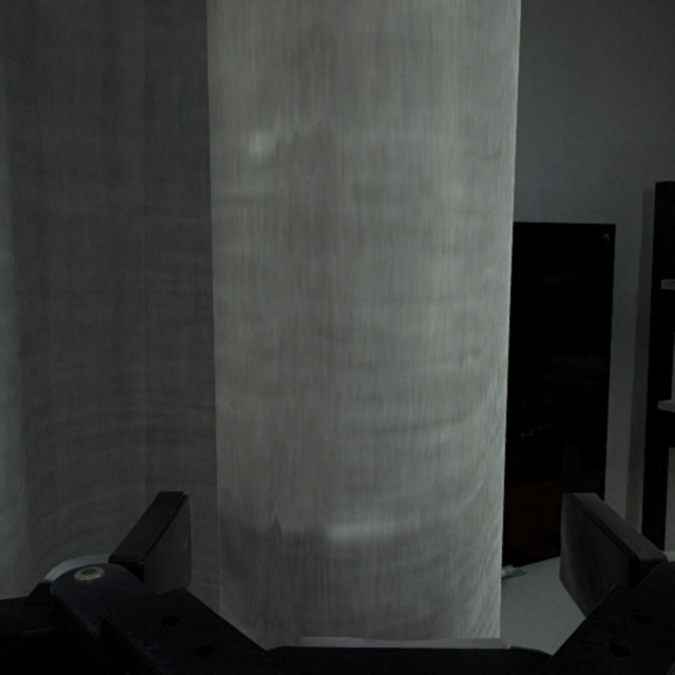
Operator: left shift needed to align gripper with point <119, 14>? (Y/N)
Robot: Y
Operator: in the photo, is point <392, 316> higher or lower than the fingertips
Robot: Higher
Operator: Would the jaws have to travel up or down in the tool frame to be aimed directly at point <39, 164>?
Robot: Up
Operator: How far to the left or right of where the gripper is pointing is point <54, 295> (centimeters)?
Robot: Left: 10.5 cm
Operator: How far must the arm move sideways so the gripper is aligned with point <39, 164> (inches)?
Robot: Left: 4.2 in
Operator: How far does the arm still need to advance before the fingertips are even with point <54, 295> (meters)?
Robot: 0.065 m
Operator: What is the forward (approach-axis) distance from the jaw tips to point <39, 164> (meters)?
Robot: 0.061 m
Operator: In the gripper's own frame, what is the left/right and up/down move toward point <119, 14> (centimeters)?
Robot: Left: 8.6 cm / up: 14.9 cm
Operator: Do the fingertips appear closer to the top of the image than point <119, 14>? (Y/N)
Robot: N
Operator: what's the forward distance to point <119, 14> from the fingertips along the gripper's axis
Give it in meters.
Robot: 0.086 m
